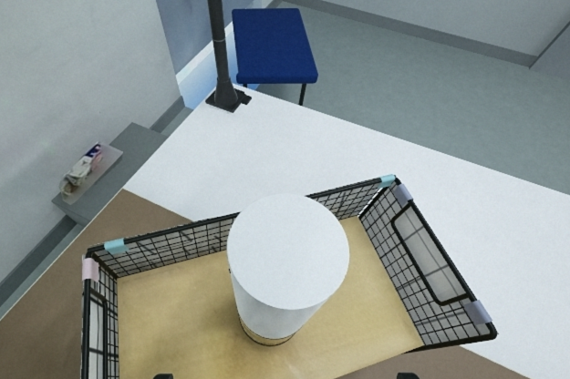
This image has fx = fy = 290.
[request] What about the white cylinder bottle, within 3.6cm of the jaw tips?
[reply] no
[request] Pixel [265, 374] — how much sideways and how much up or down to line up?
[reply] Adjust 0.8cm to the left and 13.4cm down.
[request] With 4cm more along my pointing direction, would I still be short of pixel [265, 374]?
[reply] yes
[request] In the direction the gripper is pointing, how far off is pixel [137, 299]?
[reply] Approximately 14.1cm.
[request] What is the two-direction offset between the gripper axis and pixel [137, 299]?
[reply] It's 13.7cm to the left and 9.1cm down.
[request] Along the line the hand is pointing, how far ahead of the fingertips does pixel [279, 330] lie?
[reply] Pixel [279, 330] is 4.1cm ahead.
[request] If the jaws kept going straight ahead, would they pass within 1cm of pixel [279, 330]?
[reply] no
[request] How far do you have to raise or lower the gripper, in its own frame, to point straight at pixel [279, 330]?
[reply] The gripper should go 2.7cm down.
